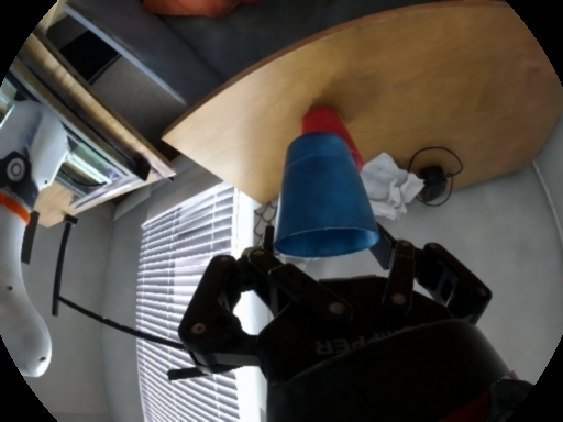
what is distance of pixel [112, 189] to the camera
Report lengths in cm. about 38.2cm
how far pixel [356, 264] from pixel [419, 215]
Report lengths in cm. about 23.3cm
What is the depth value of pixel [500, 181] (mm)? about 394mm
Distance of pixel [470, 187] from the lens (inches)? about 17.9in
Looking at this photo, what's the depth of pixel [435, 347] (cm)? about 2.8cm
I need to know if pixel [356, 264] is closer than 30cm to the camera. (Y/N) N
